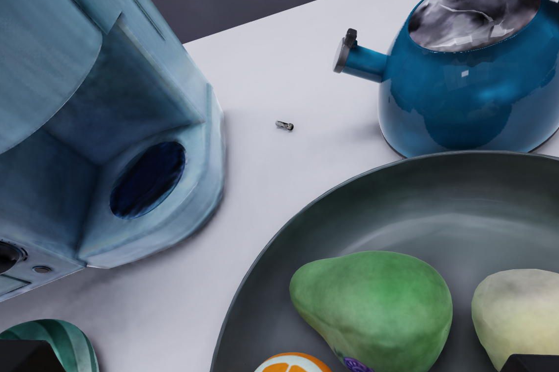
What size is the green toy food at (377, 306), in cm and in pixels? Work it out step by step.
Physical size ≈ 6.1 cm
Edge pixels: (330, 348), (427, 263)
Apparent size = √((427 - 330)² + (348 - 263)²) = 129 px
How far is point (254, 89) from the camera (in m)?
0.363
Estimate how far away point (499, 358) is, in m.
0.126
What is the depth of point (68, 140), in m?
0.295
